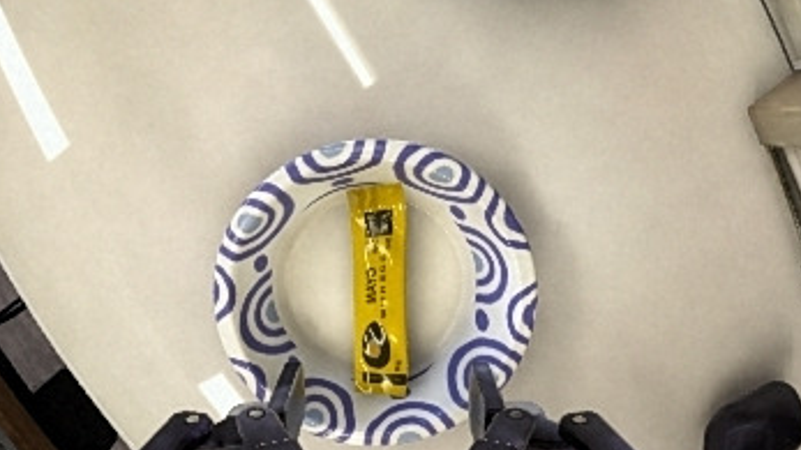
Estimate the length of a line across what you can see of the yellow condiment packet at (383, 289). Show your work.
Real size ≈ 2.5 cm
Opposite edges: (353, 291), (406, 289)
Apparent size = sqrt((406 - 353)^2 + (291 - 289)^2) = 53 px
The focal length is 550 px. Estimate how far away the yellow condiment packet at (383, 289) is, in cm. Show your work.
Depth = focal length * real size / apparent size = 550 * 2.5 / 53 = 25.9 cm
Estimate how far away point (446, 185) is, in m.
0.239
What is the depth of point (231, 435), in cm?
14.5
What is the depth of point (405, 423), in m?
0.254
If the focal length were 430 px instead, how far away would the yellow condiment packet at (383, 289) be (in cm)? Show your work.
Depth = focal length * real size / apparent size = 430 * 2.5 / 53 = 20.3 cm
